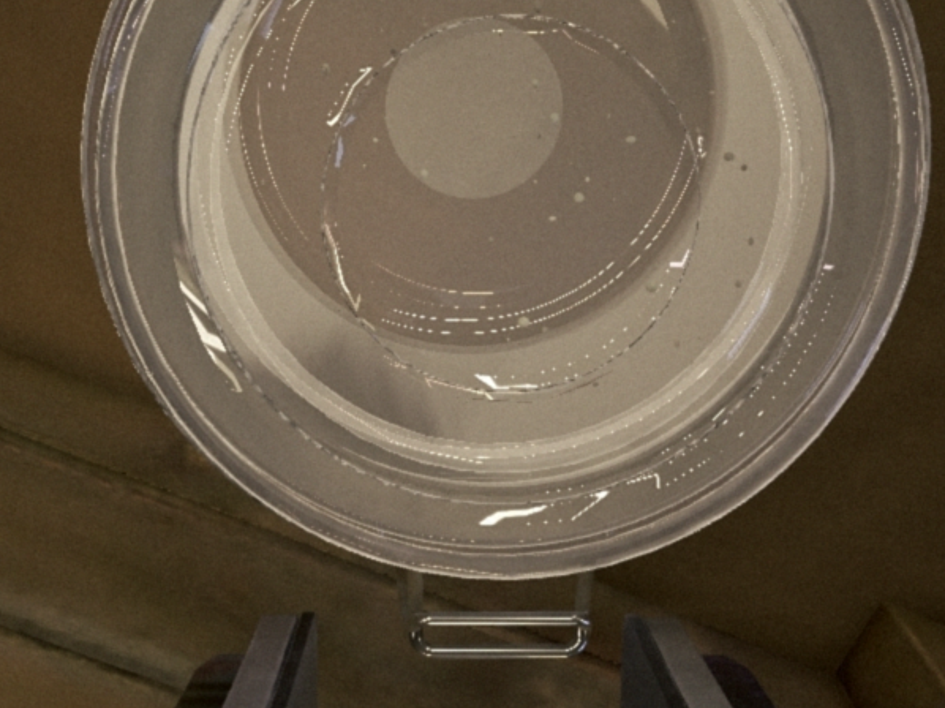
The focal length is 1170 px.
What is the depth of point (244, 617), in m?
0.190
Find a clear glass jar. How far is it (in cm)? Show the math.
Pixel: (433, 141)
Edge pixels: (103, 296), (902, 296)
Size in the image = 902 - 103 = 799 px
Physical size ≈ 8.7 cm
Depth = focal length × physical size / size in the image = 1170 × 8.7 / 799 = 12.7 cm
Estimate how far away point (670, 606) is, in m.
0.261
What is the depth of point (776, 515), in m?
0.254
